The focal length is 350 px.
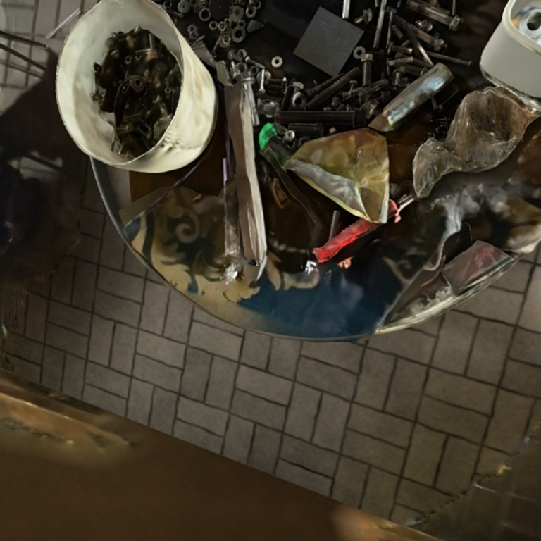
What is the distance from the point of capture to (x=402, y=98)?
1.164 ft

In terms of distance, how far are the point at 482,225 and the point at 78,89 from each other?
0.468 meters

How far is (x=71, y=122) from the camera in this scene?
0.366 metres

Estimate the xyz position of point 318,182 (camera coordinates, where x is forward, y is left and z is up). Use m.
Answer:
(0.378, -0.052, 0.097)

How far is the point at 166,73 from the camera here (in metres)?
0.377

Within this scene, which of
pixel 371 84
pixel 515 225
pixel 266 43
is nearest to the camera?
pixel 515 225

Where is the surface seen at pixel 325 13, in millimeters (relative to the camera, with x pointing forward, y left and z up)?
(393, -62, 293)

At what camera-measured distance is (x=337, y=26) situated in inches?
15.42

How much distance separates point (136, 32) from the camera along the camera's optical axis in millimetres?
364

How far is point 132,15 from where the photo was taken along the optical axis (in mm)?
358

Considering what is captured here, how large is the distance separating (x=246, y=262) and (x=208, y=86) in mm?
202

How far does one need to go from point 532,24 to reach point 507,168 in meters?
0.139

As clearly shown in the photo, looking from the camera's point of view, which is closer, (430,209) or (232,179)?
(430,209)

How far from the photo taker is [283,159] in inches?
15.83

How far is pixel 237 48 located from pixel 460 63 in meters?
0.253

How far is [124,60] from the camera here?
1.257ft

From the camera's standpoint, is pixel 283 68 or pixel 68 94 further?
pixel 283 68
